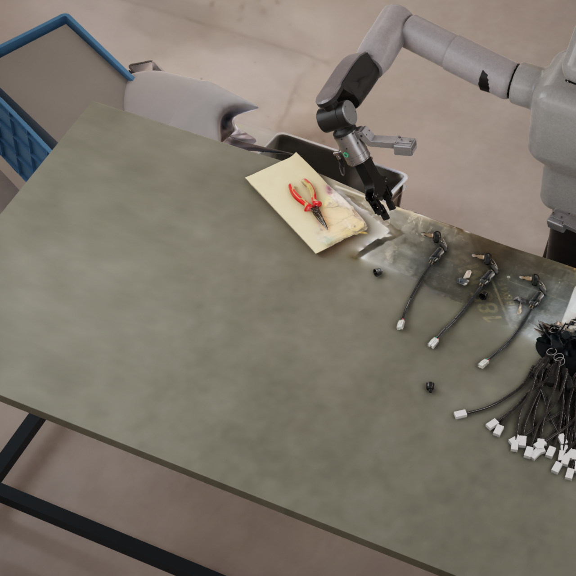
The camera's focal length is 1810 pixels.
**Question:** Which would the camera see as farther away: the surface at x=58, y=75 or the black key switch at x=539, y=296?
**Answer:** the surface at x=58, y=75

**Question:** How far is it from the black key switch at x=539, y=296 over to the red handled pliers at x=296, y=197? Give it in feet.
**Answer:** about 2.1 ft

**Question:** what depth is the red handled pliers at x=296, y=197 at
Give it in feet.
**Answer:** about 14.4 ft

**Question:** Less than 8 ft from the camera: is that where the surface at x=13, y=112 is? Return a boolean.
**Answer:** false

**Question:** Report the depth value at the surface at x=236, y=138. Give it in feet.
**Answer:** about 17.1 ft

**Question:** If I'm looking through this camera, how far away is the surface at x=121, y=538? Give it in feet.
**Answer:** about 15.2 ft

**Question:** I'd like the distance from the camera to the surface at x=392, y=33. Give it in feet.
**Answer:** about 13.8 ft

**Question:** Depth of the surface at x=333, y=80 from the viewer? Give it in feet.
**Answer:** about 13.5 ft

